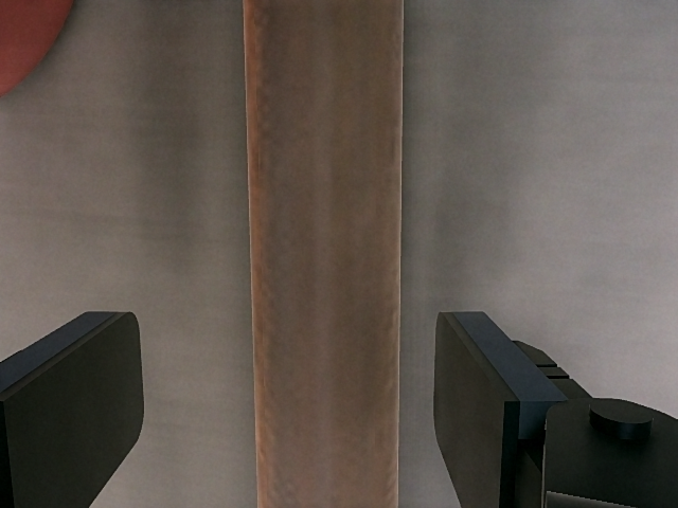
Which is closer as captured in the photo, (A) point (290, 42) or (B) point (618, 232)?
(A) point (290, 42)

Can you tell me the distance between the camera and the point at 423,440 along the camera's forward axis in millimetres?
120

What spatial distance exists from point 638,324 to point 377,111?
0.064 metres

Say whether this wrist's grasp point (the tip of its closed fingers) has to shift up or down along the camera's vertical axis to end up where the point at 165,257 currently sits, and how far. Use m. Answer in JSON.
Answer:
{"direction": "up", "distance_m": 0.019}

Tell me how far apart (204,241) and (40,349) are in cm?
5.3

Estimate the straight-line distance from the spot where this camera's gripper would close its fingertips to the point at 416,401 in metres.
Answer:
0.038

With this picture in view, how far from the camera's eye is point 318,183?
0.088 metres

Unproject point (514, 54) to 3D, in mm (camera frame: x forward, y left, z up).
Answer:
(106, -32, 36)

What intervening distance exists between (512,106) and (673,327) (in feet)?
0.167

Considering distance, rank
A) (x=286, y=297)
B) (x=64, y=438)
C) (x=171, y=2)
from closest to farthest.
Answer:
(x=64, y=438) → (x=286, y=297) → (x=171, y=2)

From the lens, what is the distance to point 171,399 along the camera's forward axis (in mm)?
130

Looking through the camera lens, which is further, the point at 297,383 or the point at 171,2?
the point at 171,2

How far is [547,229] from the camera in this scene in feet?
0.358

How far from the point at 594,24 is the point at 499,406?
7.7 centimetres

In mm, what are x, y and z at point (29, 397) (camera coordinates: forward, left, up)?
(62, 33, -15)

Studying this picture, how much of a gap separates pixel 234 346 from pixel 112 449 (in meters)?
0.043

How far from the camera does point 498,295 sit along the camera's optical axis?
113mm

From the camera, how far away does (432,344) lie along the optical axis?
0.117 meters

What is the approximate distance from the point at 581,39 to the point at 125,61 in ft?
0.293

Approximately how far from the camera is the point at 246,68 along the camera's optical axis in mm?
94

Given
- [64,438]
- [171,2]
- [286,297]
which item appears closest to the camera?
[64,438]

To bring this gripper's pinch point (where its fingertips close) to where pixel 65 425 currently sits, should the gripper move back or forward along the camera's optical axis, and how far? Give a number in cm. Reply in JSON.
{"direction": "back", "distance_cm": 2.2}

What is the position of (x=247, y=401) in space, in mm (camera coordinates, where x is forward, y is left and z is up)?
(127, 20, -32)

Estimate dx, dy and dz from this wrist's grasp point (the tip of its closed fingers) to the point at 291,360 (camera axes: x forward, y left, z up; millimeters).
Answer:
(2, -1, 3)

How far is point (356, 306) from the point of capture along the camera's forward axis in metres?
0.092

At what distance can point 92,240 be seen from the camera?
0.420ft
